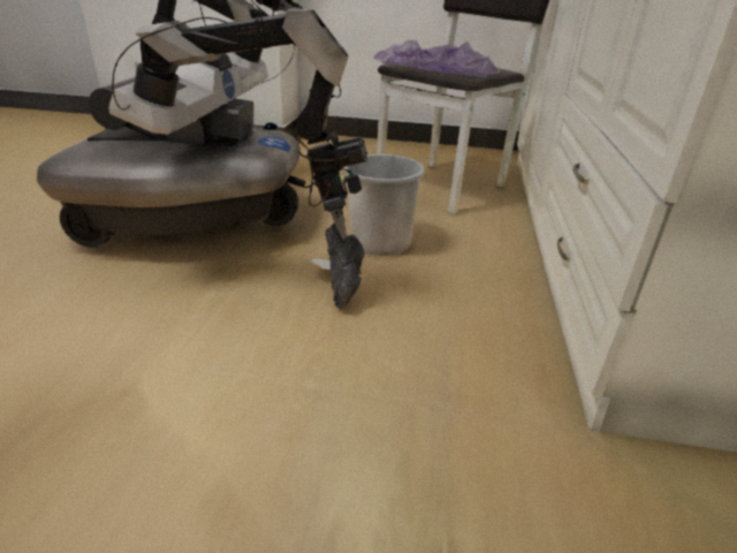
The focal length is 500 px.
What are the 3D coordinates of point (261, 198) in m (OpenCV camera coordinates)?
(-0.300, -0.219, 1.410)

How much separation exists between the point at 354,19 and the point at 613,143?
1700 mm

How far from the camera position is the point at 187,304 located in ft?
3.965

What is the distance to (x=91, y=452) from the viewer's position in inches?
32.74

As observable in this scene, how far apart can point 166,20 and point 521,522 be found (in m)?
1.402

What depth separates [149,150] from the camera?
133.8 centimetres

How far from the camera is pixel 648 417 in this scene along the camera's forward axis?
0.882 metres

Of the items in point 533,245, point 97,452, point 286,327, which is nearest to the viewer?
point 97,452

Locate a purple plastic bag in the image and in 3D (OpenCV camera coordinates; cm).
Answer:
(440,61), at (22.6, -67.4, 157.2)

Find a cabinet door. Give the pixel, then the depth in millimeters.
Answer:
(646,107), 793 millimeters

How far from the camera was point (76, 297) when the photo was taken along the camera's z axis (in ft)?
3.984

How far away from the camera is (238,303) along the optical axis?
1.222m

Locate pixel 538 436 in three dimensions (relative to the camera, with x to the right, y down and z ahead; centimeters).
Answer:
(30.6, 28.7, 90.1)

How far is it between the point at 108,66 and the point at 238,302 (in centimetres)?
172.7

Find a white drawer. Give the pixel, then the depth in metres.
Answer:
[608, 209], 0.885 metres

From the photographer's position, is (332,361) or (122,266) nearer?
(332,361)

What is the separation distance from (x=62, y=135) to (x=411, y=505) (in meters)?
2.410

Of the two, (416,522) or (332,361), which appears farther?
(332,361)

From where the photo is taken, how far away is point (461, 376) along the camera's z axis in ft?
3.378

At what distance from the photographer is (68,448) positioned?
83.6 cm
